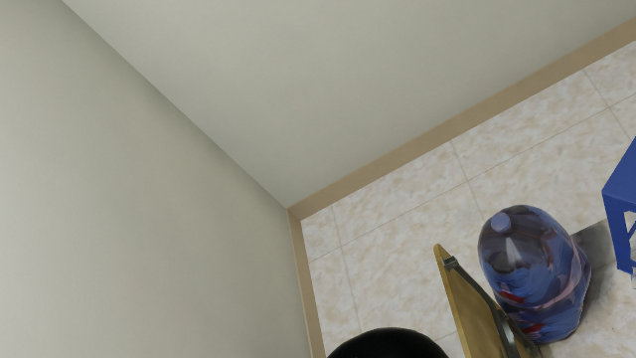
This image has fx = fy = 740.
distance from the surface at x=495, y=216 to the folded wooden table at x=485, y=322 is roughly 0.32 metres
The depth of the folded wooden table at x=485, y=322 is 2.09 metres.
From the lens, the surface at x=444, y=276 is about 1.98 metres away.
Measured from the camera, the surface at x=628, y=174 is 2.11 metres away.
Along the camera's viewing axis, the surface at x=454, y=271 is 2.07 metres out.
